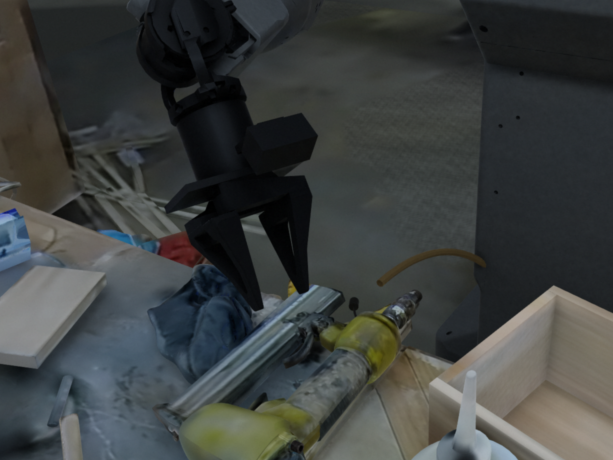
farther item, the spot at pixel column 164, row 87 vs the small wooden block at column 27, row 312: The small wooden block at column 27, row 312
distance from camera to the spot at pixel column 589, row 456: 22.6in
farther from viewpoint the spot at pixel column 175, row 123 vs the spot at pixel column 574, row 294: The spot at pixel column 574, row 294
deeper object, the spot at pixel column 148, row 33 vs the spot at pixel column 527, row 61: The spot at pixel column 527, row 61
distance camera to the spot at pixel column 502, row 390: 23.3in
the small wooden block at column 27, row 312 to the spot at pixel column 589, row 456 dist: 21.5in
